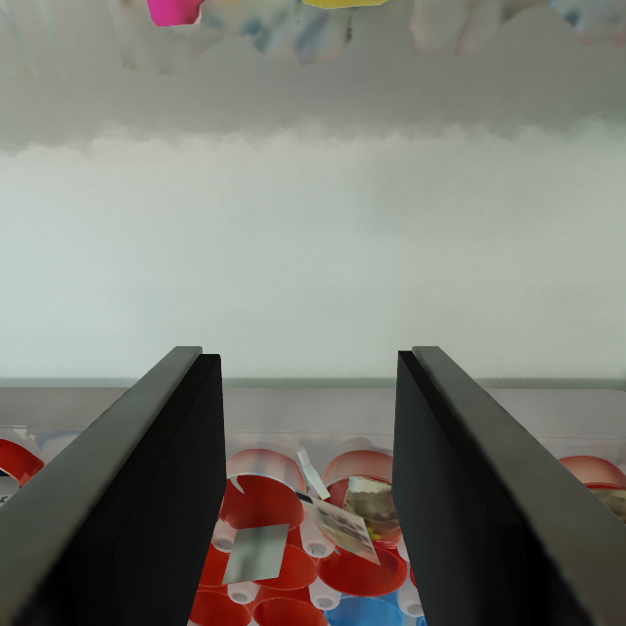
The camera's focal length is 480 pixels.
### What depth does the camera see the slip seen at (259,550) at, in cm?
about 14.9 cm

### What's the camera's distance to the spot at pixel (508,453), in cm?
about 4.2 cm

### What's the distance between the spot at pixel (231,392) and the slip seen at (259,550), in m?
about 0.051 m

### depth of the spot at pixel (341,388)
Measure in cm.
about 16.2 cm

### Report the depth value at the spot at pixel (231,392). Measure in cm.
about 16.6 cm

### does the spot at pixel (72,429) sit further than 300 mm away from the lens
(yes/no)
no

